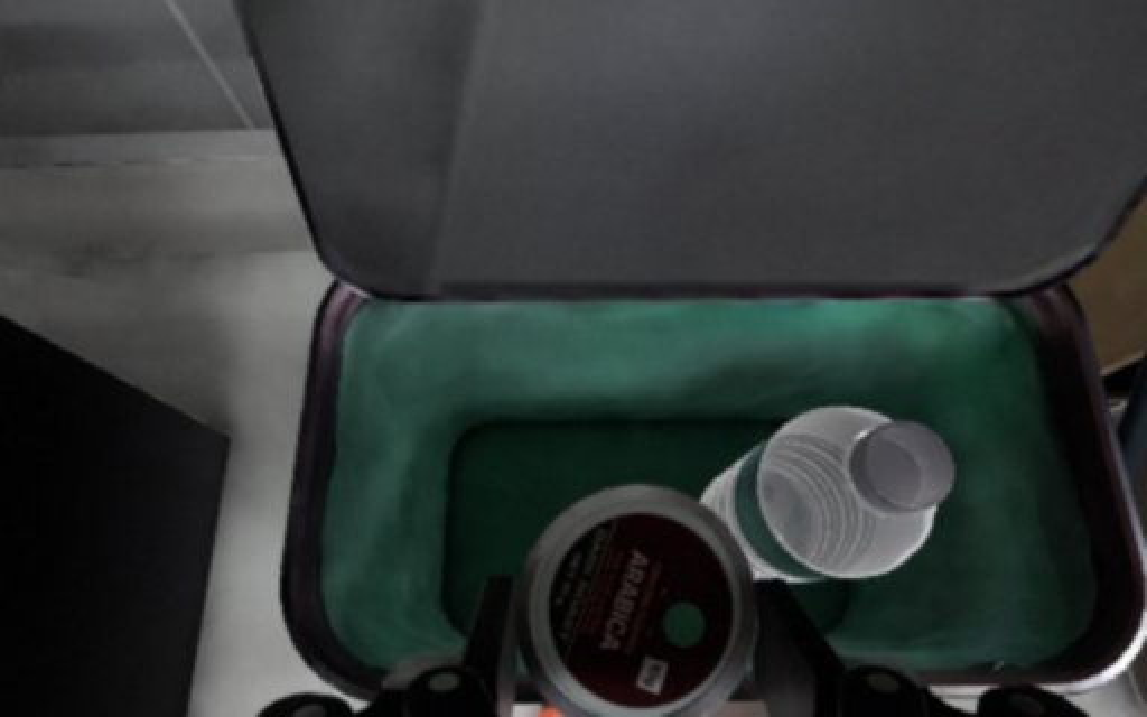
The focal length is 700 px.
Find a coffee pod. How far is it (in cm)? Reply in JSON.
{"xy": [601, 585], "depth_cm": 14.7}
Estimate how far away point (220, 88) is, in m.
0.34
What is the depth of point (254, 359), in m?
0.43
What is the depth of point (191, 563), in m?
0.37
